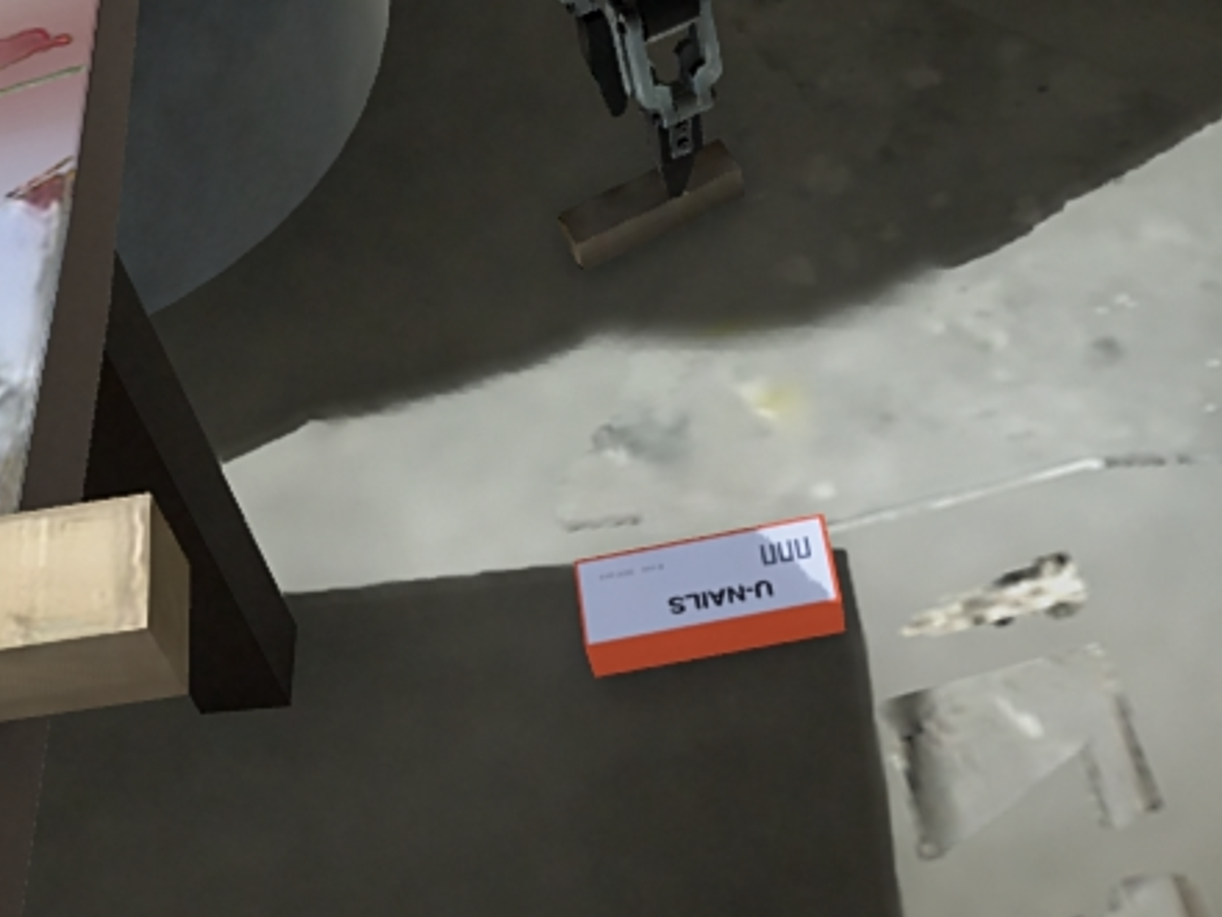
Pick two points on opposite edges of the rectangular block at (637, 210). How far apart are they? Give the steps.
Physical span ≈ 8.7 cm
Edge pixels: (566, 244), (737, 164)
Apparent span = √((737 - 566)² + (244 - 164)²) = 189 px
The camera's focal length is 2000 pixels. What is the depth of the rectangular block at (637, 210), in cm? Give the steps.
Distance from the camera = focal length · physical span / apparent span = 2000 · 8.7 / 189 = 92.1 cm
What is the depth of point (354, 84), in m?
0.895
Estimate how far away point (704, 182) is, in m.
0.921
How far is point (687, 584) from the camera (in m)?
0.812
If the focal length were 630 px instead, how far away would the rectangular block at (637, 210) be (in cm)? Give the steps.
Distance from the camera = focal length · physical span / apparent span = 630 · 8.7 / 189 = 29.0 cm
